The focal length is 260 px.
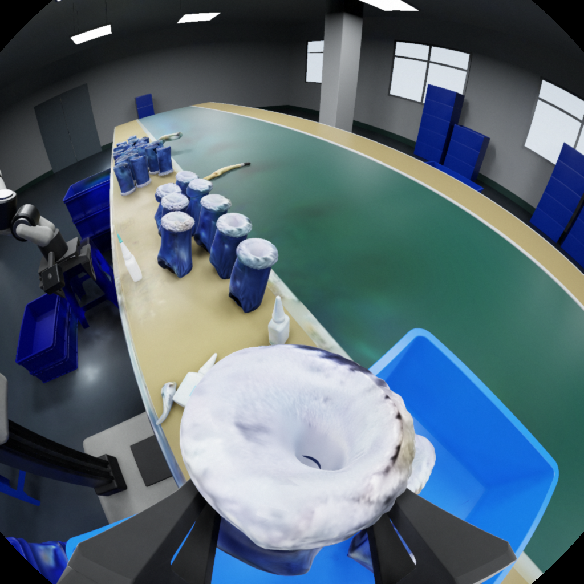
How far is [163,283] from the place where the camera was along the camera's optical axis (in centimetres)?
65.9

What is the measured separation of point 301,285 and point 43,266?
0.62 meters

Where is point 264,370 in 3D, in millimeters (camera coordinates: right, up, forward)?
(-11, -31, 100)

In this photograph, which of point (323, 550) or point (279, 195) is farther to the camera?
point (279, 195)

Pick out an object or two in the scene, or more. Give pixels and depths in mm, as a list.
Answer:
- blue cylinder [125,188]: 1030 mm

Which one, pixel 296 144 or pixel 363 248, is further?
pixel 296 144

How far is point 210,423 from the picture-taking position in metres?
0.07

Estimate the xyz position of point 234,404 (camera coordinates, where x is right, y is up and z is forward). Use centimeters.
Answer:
(-2.0, -3.8, 8.2)

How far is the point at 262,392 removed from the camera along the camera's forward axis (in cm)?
9.3

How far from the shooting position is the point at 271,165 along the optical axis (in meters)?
1.26

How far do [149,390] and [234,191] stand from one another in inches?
34.06

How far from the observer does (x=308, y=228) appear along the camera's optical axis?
0.85m

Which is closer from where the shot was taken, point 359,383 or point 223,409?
point 223,409

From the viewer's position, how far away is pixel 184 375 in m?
0.49

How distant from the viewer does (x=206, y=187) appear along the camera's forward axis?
720 millimetres

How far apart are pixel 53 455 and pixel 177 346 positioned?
59.9cm

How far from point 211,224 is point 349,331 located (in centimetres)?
45.2

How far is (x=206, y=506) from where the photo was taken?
0.08 meters
